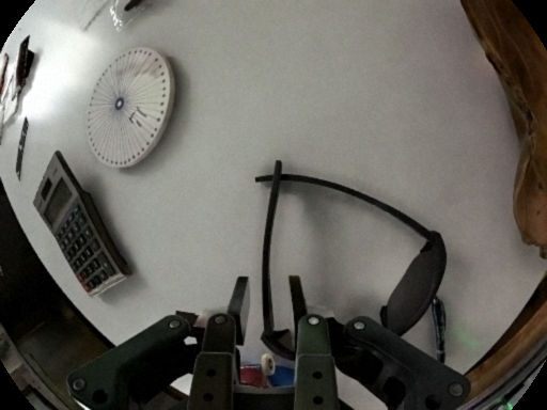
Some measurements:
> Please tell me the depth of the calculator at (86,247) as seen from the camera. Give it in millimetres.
The calculator at (86,247) sits about 157 mm away.
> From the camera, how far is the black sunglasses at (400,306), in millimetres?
Roughly 126 mm from the viewpoint.
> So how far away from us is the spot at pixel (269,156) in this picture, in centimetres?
Its depth is about 13.4 cm.
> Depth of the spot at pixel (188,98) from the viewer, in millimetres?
Its depth is about 132 mm.
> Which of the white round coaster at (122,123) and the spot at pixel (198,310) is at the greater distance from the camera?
The spot at pixel (198,310) is more distant.
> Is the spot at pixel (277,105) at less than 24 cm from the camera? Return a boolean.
True
